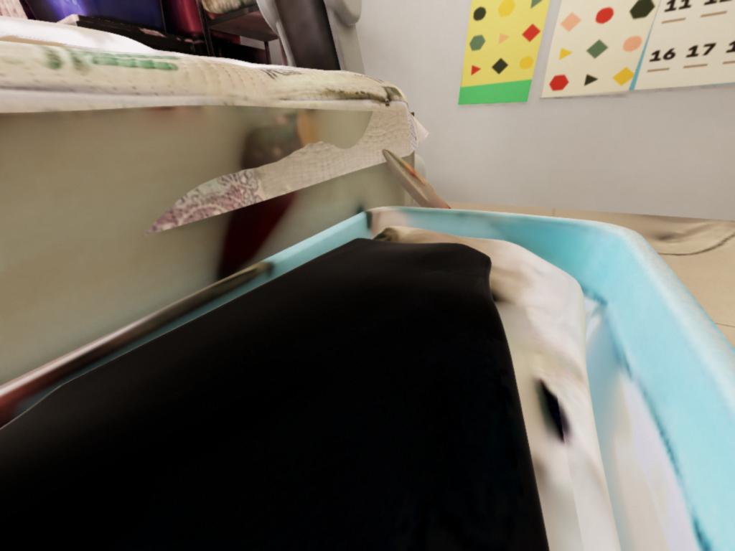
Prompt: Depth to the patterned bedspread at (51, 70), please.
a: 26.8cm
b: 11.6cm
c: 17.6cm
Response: c: 17.6cm

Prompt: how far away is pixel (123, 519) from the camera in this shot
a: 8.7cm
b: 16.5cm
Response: a: 8.7cm

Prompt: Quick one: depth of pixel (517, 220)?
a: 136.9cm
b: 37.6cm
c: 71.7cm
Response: b: 37.6cm

